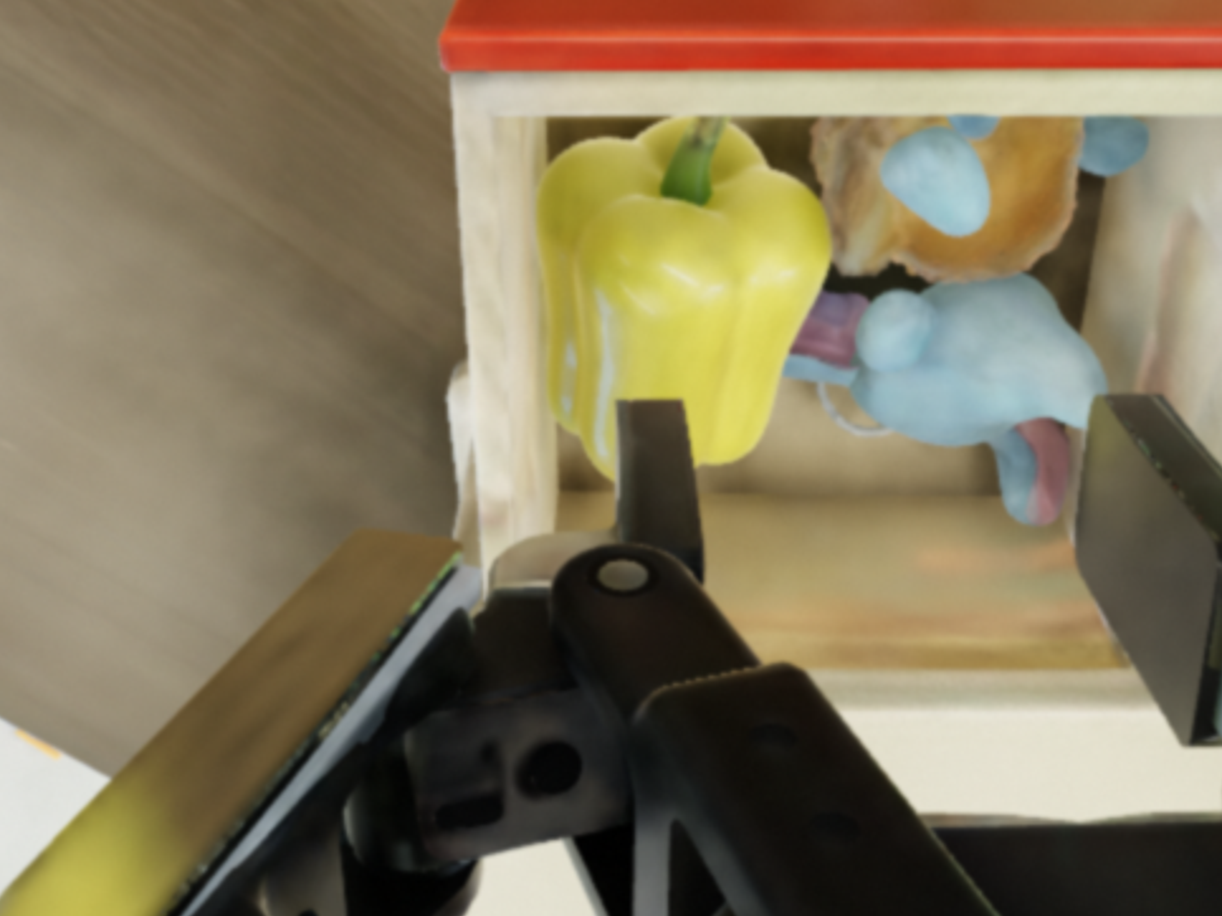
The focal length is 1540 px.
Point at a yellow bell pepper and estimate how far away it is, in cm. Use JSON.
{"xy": [674, 289], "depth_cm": 24.4}
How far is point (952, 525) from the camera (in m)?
0.311
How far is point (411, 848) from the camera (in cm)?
12.4
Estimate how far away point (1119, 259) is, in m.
0.274
